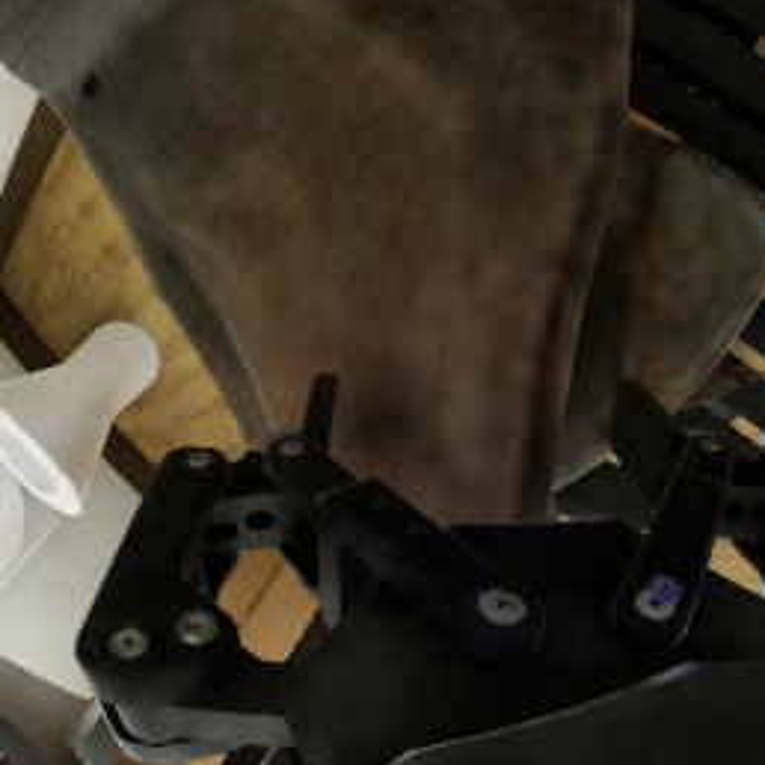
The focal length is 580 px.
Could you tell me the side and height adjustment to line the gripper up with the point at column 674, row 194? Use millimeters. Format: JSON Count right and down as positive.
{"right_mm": 62, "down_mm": -61}

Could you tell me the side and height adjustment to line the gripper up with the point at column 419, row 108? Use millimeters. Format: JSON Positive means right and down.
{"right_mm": -17, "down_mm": -82}

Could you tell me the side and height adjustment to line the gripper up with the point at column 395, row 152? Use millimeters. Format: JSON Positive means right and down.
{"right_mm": -24, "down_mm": -68}

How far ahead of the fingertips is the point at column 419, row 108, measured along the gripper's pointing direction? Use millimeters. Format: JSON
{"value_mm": 17}

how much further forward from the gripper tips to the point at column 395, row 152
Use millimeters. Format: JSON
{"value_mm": 25}

